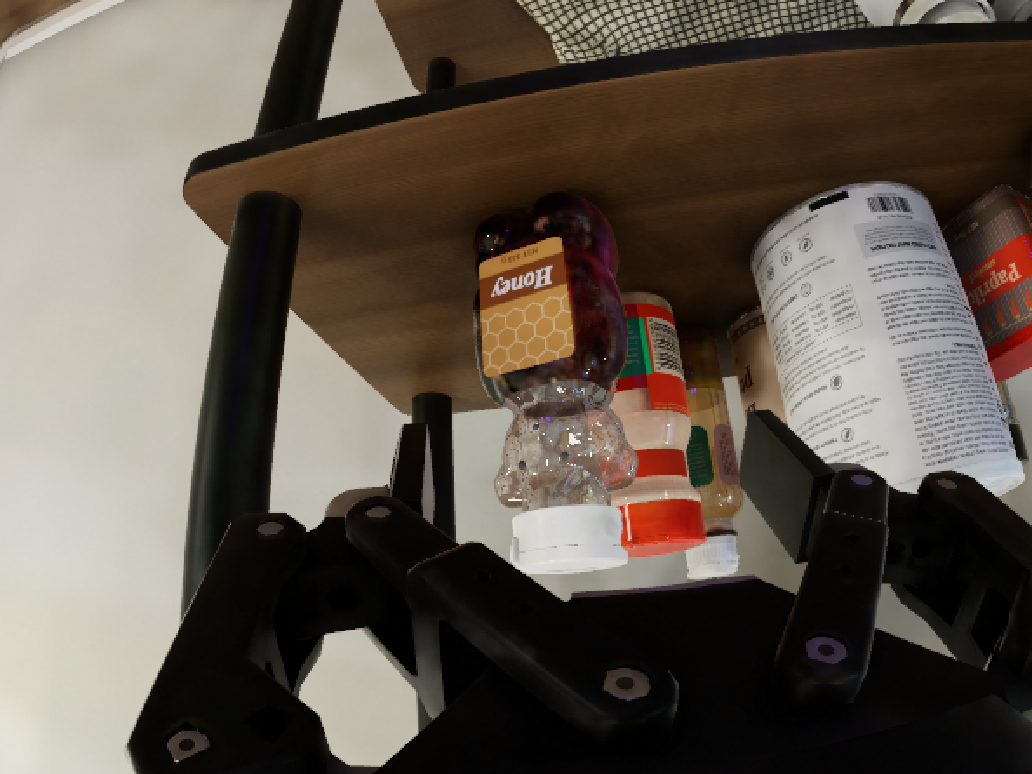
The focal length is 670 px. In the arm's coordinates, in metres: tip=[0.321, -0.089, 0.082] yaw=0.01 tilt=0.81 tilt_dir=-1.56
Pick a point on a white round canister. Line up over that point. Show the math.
White round canister: at (919, 346)
Where the gripper would land: (550, 99)
Error right in the image ≈ 0.147 m
Error up in the image ≈ -0.038 m
Image right, in the arm's axes = (cos(yaw), sin(yaw)) = (cos(0.01), sin(0.01)) = (1.000, 0.010)
Image up, in the arm's axes = (-sin(yaw), cos(yaw)) = (-0.010, 1.000)
Move = error right × image right + error up × image up = 0.147 × (1.000, 0.010) + (-0.038) × (-0.010, 1.000) = (0.147, -0.037) m
Goal = tip + move = (0.321, -0.089) + (0.147, -0.037) = (0.468, -0.126) m
Length of the move = √(0.147² + (-0.037)²) = 0.152 m
Lined up before moving (within 0.02 m)? 0.152 ≥ 0.02, so no
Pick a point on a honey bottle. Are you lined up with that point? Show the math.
Honey bottle: at (552, 266)
Where the gripper would land: (550, 99)
Error right in the image ≈ 0.002 m
Error up in the image ≈ -0.052 m
Image right, in the arm's axes = (cos(yaw), sin(yaw)) = (cos(0.01), sin(0.01)) = (1.000, 0.010)
Image up, in the arm's axes = (-sin(yaw), cos(yaw)) = (-0.010, 1.000)
Move = error right × image right + error up × image up = 0.002 × (1.000, 0.010) + (-0.052) × (-0.010, 1.000) = (0.003, -0.052) m
Goal = tip + move = (0.321, -0.089) + (0.003, -0.052) = (0.324, -0.141) m
Length of the move = √(0.003² + (-0.052)²) = 0.052 m
Lined up (within 0.02 m)? 0.052 ≥ 0.02, so no
